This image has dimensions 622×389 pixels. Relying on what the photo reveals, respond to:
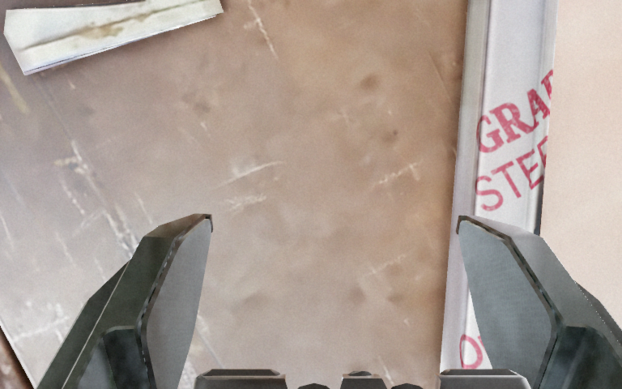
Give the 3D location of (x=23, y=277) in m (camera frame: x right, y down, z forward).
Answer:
(-0.165, 0.048, 0.274)

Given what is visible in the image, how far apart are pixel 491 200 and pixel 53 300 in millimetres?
250

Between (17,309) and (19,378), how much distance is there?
1.70 inches

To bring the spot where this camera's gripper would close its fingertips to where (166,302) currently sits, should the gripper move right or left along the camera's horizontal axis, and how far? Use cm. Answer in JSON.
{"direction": "left", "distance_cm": 3.3}

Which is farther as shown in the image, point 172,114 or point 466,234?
point 172,114

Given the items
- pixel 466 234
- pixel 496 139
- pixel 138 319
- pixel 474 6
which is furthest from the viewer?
pixel 474 6

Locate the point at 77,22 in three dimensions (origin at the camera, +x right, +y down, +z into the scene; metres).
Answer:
(-0.132, -0.097, 0.269)

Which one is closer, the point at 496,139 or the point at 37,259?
the point at 496,139

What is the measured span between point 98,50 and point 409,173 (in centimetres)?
19.1

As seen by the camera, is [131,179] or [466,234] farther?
[131,179]

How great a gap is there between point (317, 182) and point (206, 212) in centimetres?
6.7

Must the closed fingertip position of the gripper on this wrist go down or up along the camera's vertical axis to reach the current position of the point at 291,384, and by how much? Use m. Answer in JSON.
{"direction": "down", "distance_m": 0.107}

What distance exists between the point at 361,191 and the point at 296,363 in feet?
0.360

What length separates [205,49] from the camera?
0.276 meters

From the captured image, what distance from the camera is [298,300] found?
0.284 m

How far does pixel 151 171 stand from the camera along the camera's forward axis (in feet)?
0.907

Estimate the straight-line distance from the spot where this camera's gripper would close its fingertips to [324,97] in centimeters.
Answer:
16.3

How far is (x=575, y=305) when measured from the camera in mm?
81

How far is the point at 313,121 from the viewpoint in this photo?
281mm

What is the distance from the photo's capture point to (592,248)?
0.292 m

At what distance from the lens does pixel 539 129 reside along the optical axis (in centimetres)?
23.7

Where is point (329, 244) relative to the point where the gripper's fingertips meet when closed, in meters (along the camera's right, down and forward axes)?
(0.006, 0.023, 0.153)

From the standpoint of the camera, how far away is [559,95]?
0.945 ft

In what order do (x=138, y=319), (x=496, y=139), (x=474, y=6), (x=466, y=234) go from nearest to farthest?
(x=138, y=319) → (x=466, y=234) → (x=496, y=139) → (x=474, y=6)

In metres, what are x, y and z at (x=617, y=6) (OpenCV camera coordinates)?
(0.185, -0.113, 0.288)

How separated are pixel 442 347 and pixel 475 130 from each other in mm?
130

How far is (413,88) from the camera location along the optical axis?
28.5cm
